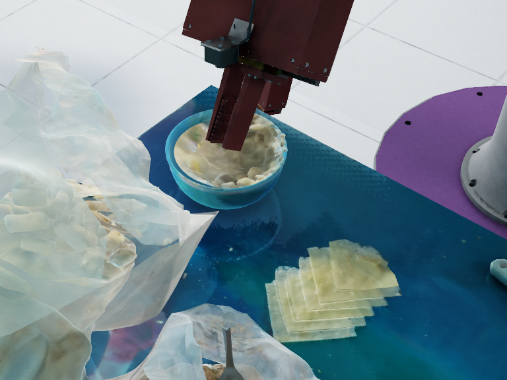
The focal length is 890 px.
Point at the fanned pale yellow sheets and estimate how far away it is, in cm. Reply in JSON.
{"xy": [348, 262], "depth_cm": 84.4}
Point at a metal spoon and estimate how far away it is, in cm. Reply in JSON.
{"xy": [230, 369], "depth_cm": 73.5}
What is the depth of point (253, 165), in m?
0.904
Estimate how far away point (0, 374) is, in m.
0.668
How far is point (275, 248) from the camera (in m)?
0.858
